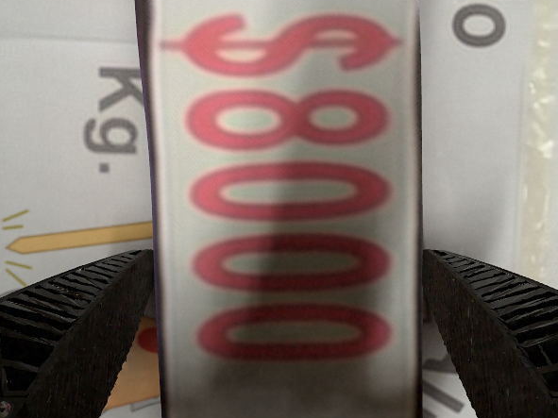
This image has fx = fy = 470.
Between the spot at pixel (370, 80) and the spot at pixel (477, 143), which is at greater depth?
the spot at pixel (477, 143)
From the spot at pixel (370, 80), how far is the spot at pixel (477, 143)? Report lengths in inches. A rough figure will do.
3 inches
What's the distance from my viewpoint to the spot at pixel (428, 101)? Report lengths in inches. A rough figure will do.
7 inches
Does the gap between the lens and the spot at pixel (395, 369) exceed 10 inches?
no
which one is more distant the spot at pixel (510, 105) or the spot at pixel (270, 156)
the spot at pixel (510, 105)
